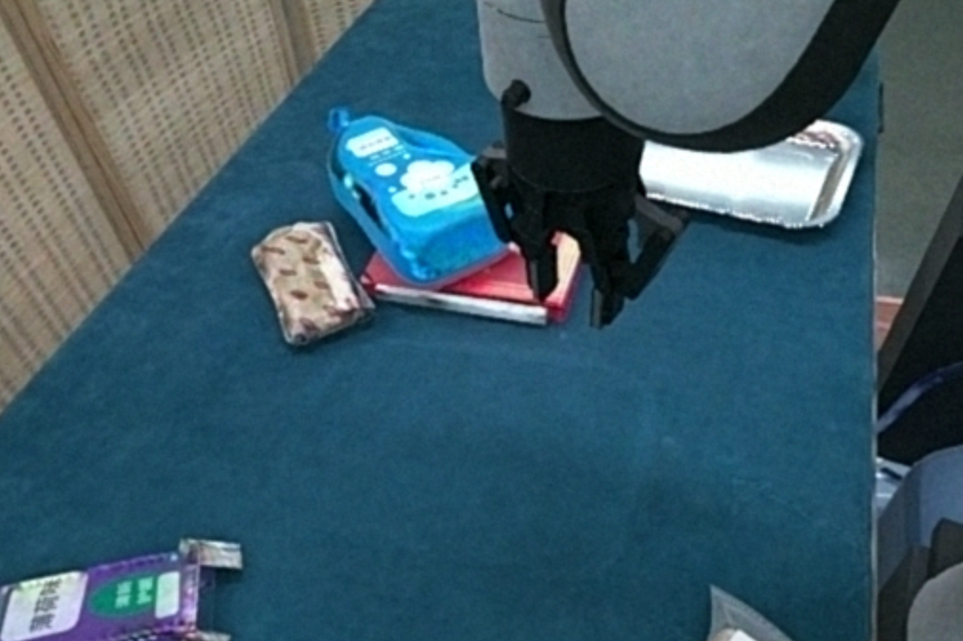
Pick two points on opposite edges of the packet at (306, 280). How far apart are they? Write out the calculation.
True span ≈ 7.7 cm
Edge pixels: (272, 295), (346, 264)
Span in pixels = √((346 - 272)² + (295 - 264)²) = 80 px
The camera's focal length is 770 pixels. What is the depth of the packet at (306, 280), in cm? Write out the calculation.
Distance = focal length × true span / span in pixels = 770 × 7.7 / 80 = 74.1 cm
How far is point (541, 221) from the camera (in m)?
0.45
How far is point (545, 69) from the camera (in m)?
0.34
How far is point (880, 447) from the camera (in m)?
0.97
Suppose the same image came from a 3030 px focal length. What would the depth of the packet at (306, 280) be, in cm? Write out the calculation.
Distance = focal length × true span / span in pixels = 3030 × 7.7 / 80 = 291.6 cm
